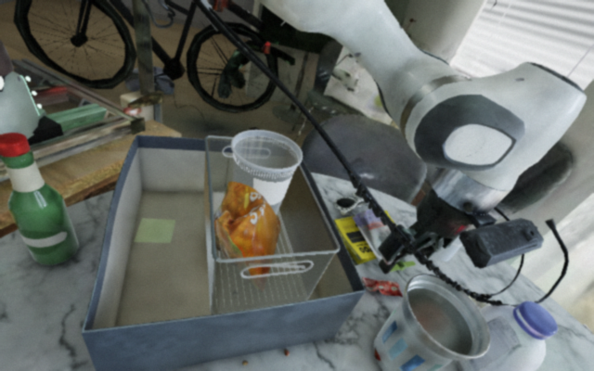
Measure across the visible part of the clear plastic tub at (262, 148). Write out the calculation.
Real size ≈ 9.8 cm
Edge pixels: (233, 153), (290, 180)
Size in pixels = √((290 − 233)² + (180 − 153)²) = 63 px
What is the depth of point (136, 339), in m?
0.248
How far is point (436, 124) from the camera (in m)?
0.292
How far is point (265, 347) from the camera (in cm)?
34.4
